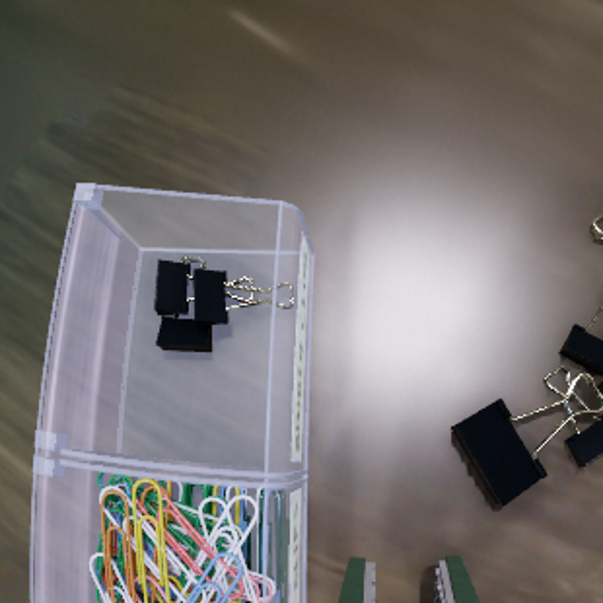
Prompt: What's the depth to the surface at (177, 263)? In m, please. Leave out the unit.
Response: 0.213

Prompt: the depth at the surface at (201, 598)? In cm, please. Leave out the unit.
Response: 17.2

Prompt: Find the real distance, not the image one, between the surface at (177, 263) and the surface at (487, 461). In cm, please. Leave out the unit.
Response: 12.9

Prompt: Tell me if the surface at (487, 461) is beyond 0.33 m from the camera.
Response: no

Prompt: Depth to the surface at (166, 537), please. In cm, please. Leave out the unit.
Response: 17.1

